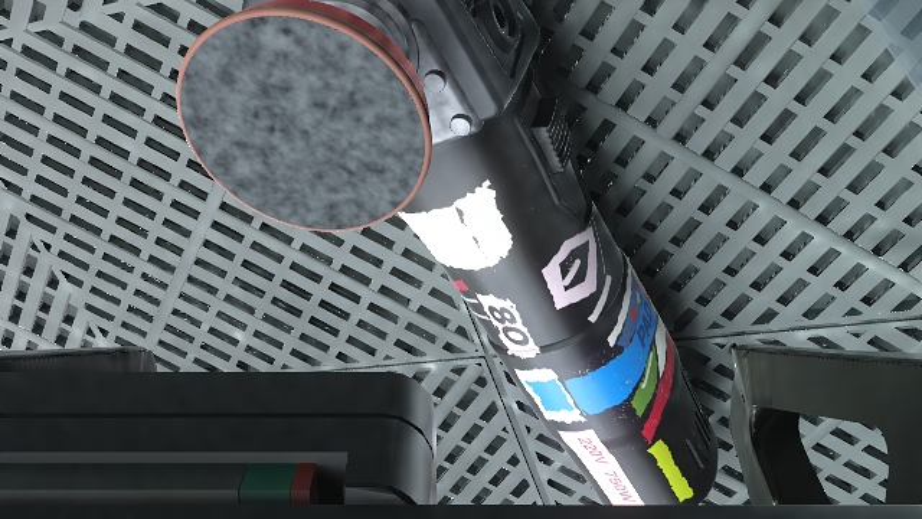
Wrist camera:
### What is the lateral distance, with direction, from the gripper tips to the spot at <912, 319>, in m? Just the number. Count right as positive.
0.187

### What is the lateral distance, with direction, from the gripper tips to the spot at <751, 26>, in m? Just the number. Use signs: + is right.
0.104

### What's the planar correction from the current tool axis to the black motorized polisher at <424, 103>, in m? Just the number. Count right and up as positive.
[-0.007, 0.024]

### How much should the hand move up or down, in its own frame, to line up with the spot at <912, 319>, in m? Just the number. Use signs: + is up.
-0.085

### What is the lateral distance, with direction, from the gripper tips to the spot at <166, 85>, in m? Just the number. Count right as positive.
-0.119

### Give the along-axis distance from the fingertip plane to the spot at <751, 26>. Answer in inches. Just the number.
9.0

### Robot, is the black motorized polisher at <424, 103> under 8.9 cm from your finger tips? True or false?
false

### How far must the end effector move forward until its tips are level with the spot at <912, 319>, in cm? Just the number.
25.9

